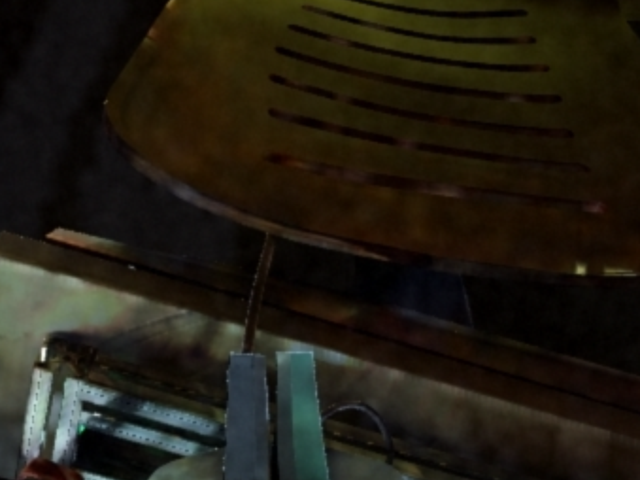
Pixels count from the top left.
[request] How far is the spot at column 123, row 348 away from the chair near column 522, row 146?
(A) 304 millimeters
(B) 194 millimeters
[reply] (A) 304 millimeters
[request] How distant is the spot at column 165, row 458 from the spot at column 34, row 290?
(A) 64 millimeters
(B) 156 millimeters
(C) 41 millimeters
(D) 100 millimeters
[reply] (B) 156 millimeters
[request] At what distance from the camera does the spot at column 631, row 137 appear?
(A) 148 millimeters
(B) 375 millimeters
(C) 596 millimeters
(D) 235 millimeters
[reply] (C) 596 millimeters
